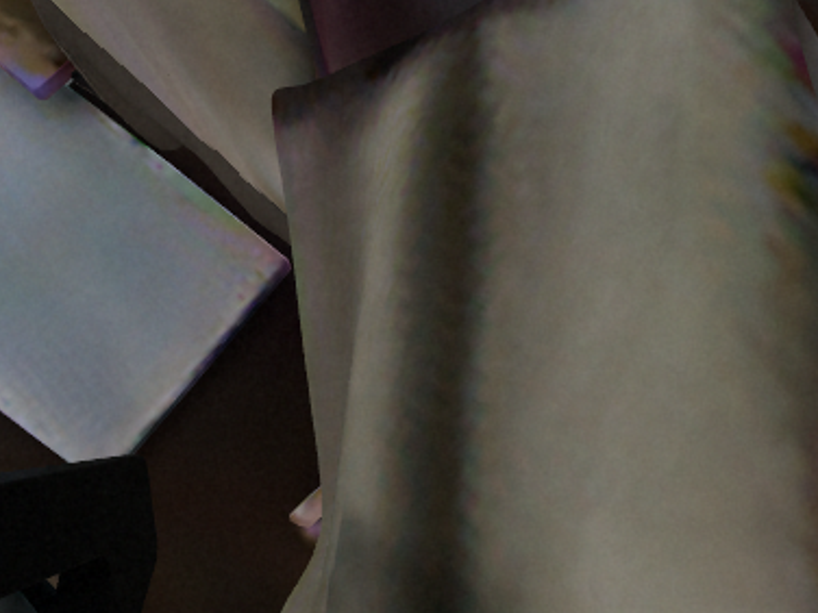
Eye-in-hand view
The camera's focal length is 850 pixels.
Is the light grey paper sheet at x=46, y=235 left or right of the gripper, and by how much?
13.5 cm to the left.
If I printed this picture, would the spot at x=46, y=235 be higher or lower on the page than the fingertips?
Higher.
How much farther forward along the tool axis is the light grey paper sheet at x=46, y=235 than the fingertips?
18.6 cm.
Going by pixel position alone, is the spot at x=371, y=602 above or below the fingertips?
Below.
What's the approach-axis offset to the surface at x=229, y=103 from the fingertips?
11.4 cm.
